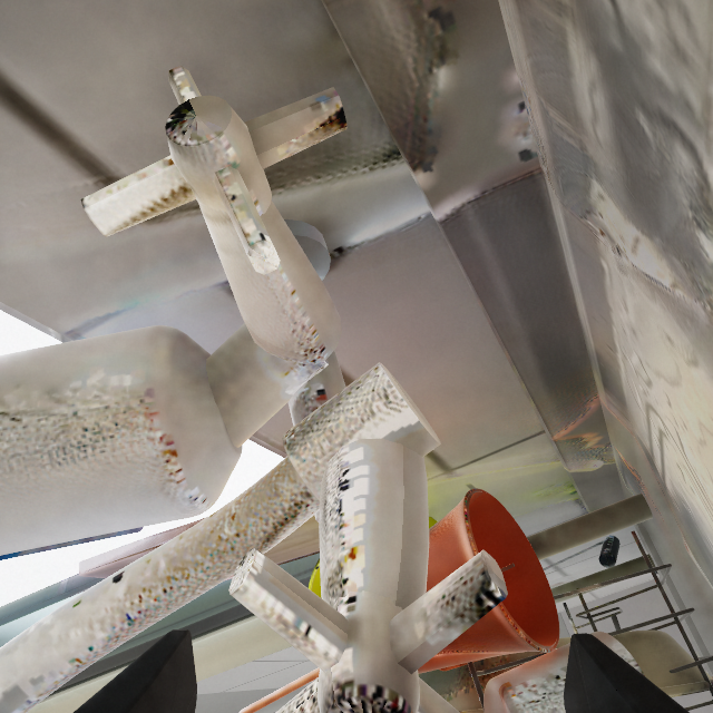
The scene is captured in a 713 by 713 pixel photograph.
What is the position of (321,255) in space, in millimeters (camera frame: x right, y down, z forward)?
(-12, -34, 222)

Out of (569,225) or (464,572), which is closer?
(464,572)

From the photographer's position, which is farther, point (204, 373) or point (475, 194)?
point (475, 194)

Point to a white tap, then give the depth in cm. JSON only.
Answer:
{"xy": [359, 429], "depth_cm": 15.6}

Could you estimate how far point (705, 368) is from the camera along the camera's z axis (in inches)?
5.93

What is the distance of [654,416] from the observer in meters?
0.26

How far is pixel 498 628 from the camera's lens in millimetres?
304

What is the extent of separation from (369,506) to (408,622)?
0.03m

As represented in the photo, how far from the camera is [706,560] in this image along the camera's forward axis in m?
0.31

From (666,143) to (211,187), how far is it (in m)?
0.08

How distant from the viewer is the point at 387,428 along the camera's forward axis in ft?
0.51

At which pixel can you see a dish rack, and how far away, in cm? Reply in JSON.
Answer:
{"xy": [565, 594], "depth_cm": 39.6}

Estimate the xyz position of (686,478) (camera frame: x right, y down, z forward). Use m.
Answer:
(0.127, 0.047, 0.251)

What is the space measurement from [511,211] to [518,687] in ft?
0.71

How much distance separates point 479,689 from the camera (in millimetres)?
338

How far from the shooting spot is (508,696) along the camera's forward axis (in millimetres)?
299

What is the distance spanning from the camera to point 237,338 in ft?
0.60

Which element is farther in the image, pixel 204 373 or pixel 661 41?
pixel 204 373

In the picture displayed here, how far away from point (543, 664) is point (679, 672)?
0.415 ft
